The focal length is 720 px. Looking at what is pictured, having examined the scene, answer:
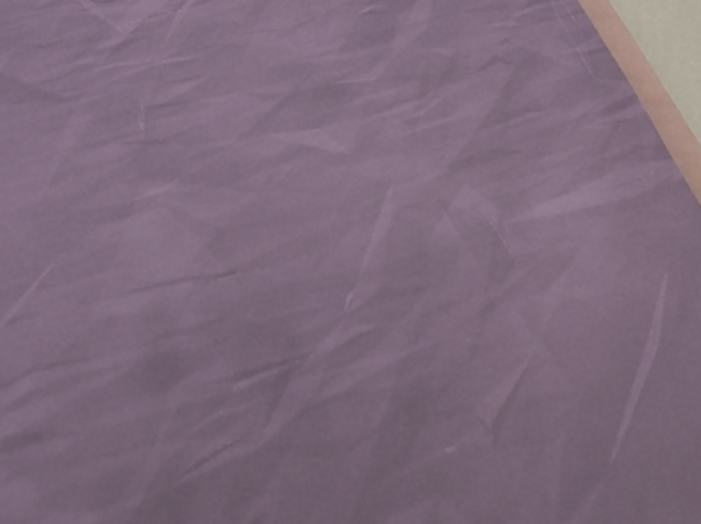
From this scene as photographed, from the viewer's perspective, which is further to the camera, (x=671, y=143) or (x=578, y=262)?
(x=671, y=143)

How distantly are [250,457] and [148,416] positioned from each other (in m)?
0.024

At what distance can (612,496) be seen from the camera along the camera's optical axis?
0.136 metres

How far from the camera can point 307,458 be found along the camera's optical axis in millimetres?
146

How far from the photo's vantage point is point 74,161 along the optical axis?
8.01 inches

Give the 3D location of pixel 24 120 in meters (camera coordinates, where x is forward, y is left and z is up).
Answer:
(0.215, 0.089, 0.038)

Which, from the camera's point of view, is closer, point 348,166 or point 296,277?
point 296,277

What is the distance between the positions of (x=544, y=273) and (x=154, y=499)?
0.325 feet

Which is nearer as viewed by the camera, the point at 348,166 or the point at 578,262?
the point at 578,262

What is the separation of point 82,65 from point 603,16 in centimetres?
16.0

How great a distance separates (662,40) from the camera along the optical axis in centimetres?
22.6

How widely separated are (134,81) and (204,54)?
2.2 cm

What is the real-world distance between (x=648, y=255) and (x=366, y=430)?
0.081 metres

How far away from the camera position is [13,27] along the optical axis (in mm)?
240

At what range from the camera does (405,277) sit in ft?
0.565

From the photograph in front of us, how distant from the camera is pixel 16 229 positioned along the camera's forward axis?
190 millimetres

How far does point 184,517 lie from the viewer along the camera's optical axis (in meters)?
0.141

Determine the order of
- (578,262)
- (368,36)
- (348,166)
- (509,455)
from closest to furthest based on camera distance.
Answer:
(509,455) → (578,262) → (348,166) → (368,36)

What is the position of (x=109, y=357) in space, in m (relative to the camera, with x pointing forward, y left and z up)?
(0.165, 0.053, -0.021)

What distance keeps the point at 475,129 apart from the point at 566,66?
0.126 feet

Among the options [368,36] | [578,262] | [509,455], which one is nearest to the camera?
[509,455]

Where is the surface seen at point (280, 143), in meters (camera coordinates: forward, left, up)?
(0.202, 0.018, 0.031)

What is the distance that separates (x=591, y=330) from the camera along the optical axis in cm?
15.9
